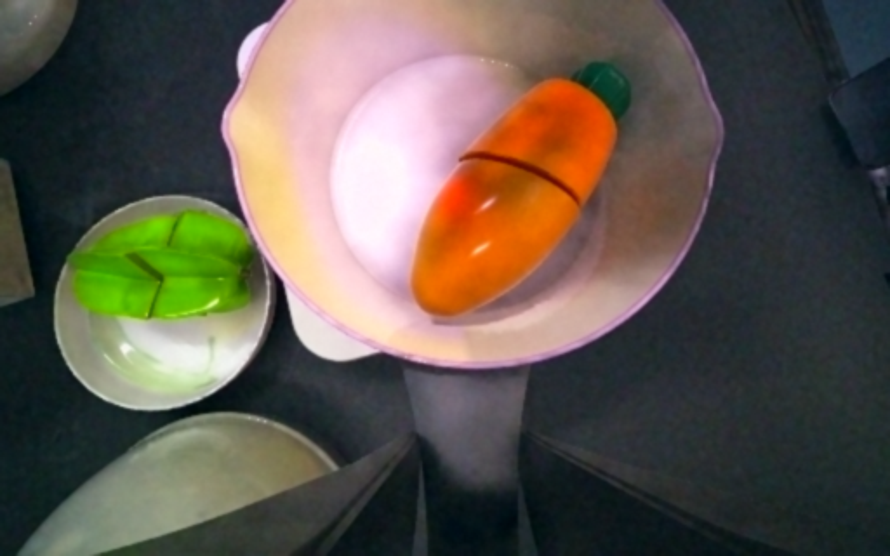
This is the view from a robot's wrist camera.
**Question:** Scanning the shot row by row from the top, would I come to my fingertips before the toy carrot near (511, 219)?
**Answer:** No.

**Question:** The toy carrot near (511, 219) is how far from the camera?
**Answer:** 7.9 centimetres.

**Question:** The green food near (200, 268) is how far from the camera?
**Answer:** 13.9 centimetres.

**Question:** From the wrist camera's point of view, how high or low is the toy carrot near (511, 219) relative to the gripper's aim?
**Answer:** 5.5 centimetres up.

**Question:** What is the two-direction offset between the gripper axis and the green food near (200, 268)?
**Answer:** 10.3 centimetres to the left and 2.1 centimetres up.

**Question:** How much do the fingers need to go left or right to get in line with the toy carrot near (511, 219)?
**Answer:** 1.0 centimetres to the right.

